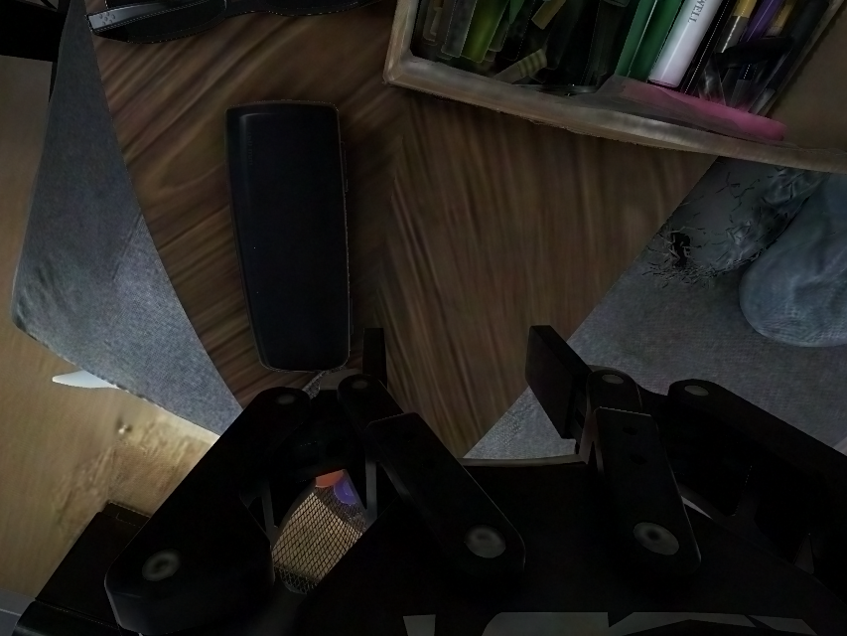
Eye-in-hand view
1. How far forward of the tool tip is the pen @ 816,9, along the tool axis? Reply in plain English.
In the gripper's forward direction, the gap from the tips to the pen @ 816,9 measures 80mm.
2. Report fingertip-to-white marker @ 692,25 range. Reply in plain English.
The gap between the jaw tips and the white marker @ 692,25 is about 181mm.
3. closest to fingertips? the black case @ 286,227 / the pencil @ 736,27
Reply in plain English.
Out of the black case and the pencil @ 736,27, the TCP is closer to the black case.
